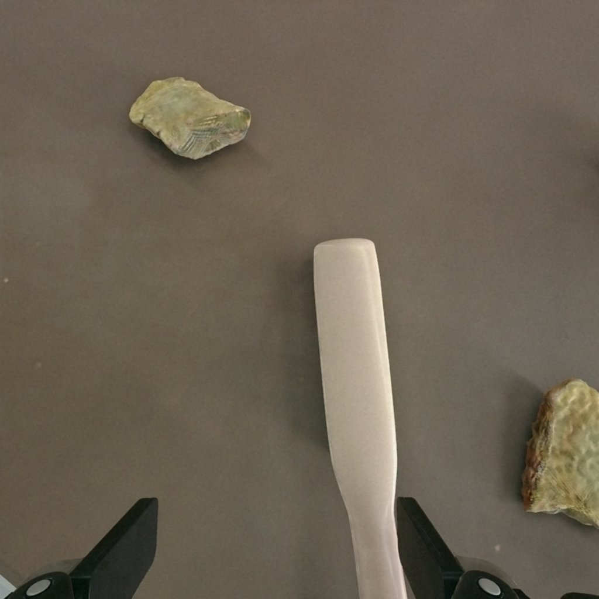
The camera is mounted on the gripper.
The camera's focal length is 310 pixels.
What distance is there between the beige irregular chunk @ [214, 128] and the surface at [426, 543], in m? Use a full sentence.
In the real scene, the beige irregular chunk @ [214, 128] and the surface at [426, 543] are separated by 0.248 m, point to point.
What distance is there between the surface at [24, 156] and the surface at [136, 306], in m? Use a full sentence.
In the real scene, the surface at [24, 156] and the surface at [136, 306] are separated by 0.152 m, point to point.
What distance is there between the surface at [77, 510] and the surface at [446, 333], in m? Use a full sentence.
In the real scene, the surface at [77, 510] and the surface at [446, 333] are separated by 0.286 m, point to point.
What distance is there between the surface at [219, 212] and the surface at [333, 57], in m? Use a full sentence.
In the real scene, the surface at [219, 212] and the surface at [333, 57] are separated by 0.161 m, point to point.
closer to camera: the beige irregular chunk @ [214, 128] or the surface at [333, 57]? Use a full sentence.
Weighing the beige irregular chunk @ [214, 128] against the surface at [333, 57] for camera distance, the nearer is the beige irregular chunk @ [214, 128].
